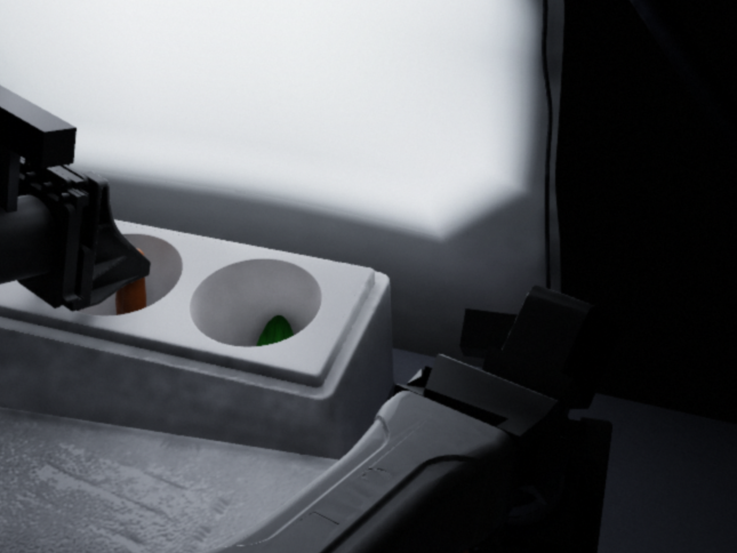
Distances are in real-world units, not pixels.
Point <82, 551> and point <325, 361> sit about 20.6cm from each other.
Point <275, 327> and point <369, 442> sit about 41.9cm from each other.
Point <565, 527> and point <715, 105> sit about 32.5cm from each other.
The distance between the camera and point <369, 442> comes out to 49.0cm.
